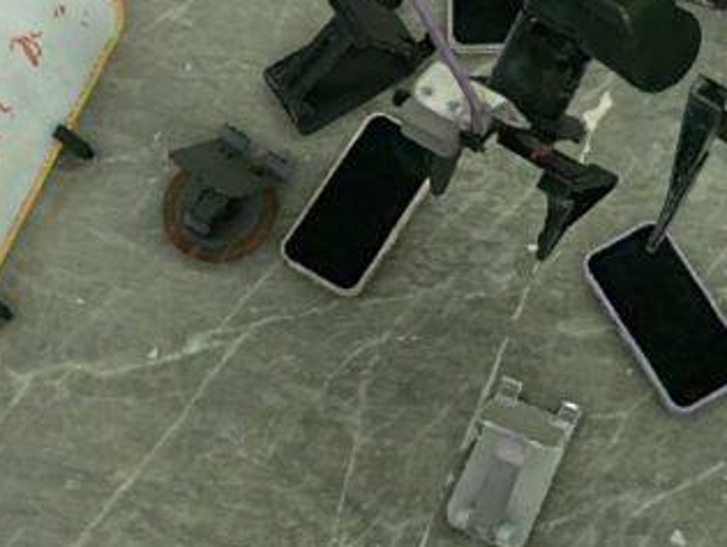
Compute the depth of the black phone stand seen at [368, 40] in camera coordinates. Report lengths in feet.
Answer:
4.0 feet.
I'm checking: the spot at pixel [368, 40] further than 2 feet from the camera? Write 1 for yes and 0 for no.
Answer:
1
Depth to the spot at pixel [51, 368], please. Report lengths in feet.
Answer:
4.1 feet.
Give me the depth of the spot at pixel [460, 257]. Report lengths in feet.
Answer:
4.1 feet.
